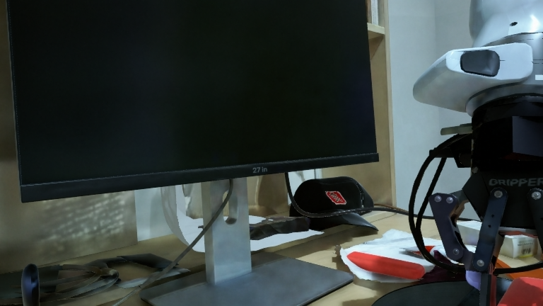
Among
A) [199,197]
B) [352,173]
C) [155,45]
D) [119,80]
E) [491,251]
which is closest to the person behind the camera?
[491,251]

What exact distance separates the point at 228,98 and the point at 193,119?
0.192ft

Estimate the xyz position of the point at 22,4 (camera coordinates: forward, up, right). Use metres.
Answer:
(0.343, 0.135, -0.227)

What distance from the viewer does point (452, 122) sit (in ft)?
5.33

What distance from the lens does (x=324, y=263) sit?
0.64 meters

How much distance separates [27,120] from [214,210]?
0.27 metres

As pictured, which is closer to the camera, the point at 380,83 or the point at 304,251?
the point at 304,251

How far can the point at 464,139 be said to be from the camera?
41.1 centimetres

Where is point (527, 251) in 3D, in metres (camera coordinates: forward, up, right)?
(0.610, -0.160, 0.415)

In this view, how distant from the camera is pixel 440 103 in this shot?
0.35 m

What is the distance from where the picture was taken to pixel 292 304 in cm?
46.5

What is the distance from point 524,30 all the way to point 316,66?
0.31 meters

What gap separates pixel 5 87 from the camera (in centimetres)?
62.4

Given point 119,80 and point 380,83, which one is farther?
point 380,83

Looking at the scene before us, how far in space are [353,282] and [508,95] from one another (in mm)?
339

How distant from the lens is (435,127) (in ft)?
5.39

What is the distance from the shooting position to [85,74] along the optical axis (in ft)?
1.23

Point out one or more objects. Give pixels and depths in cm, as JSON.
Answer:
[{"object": "black cable", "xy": [355, 210], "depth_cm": 67.1}]
